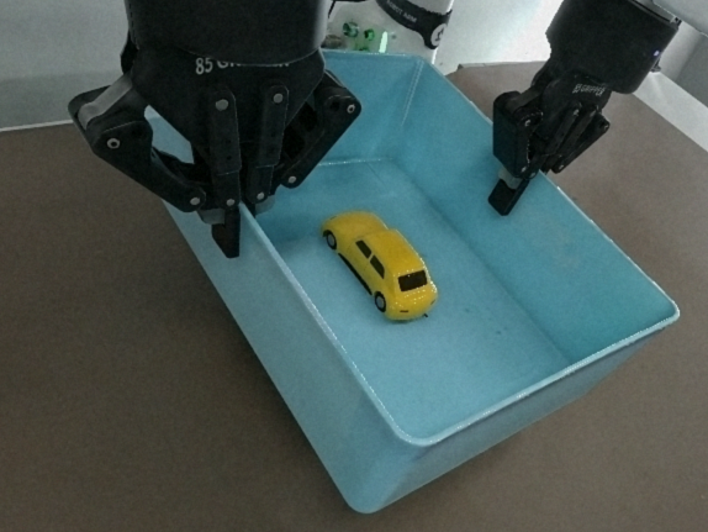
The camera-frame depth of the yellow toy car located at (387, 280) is 41.0 centimeters.
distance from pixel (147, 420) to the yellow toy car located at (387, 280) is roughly 18.1 centimeters
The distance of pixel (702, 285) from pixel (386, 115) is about 49.1 centimeters.
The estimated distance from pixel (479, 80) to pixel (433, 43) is 13.2 centimeters.
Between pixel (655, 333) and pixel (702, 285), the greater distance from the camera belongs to pixel (702, 285).
